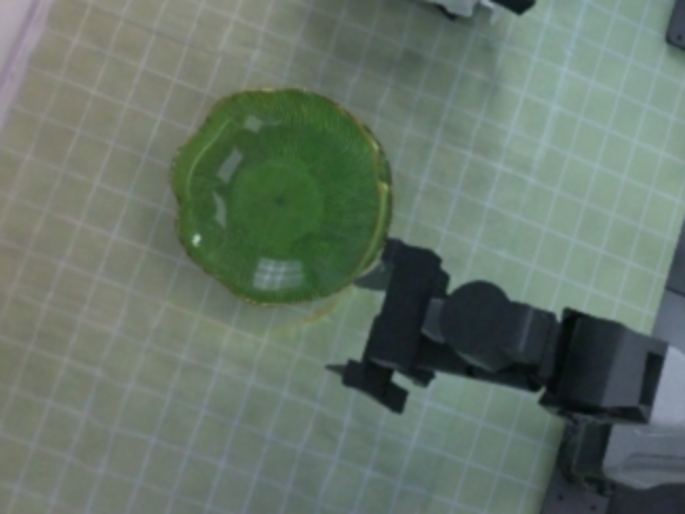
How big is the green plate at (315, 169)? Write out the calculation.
Physical span ≈ 22.4 cm
Edges: (198, 129), (368, 265)
Span in the image = √((368 − 198)² + (265 − 129)²) = 218 px
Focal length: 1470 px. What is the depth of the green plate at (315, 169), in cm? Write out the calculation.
Depth = focal length × physical span / span in the image = 1470 × 22.4 / 218 = 151.0 cm
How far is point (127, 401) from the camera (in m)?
1.465
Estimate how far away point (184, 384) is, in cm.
148.7
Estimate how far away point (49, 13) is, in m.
1.516
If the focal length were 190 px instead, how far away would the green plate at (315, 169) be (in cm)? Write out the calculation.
Depth = focal length × physical span / span in the image = 190 × 22.4 / 218 = 19.5 cm
